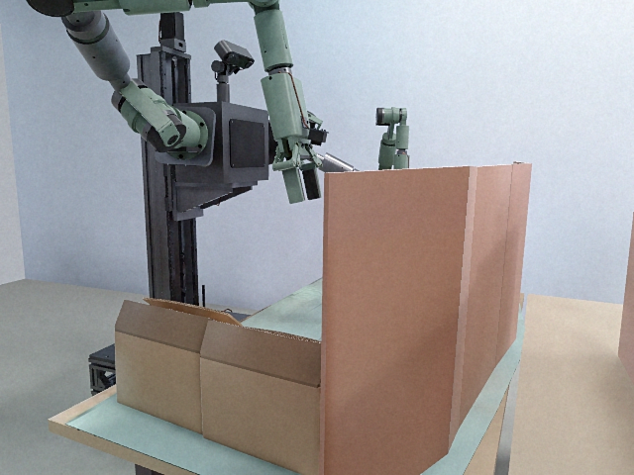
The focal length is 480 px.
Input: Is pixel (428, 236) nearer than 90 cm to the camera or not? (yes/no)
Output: Yes.
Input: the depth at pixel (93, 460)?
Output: Seen from the camera, pixel (93, 460) lies at a depth of 153.7 cm.
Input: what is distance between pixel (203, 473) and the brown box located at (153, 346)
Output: The actual distance between pixel (203, 473) and the brown box located at (153, 346) is close to 22.2 cm.
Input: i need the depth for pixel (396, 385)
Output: Pixel (396, 385) sits 60.1 cm from the camera.
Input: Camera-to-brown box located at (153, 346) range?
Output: The brown box located at (153, 346) has a depth from the camera of 78.8 cm.
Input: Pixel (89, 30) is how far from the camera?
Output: From the look of it, pixel (89, 30) is 80.4 cm from the camera.
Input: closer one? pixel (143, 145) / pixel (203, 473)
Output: Of pixel (143, 145) and pixel (203, 473), the shallower in depth is pixel (203, 473).
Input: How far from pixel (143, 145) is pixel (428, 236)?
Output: Pixel (428, 236) and pixel (143, 145) sit about 120.9 cm from each other.
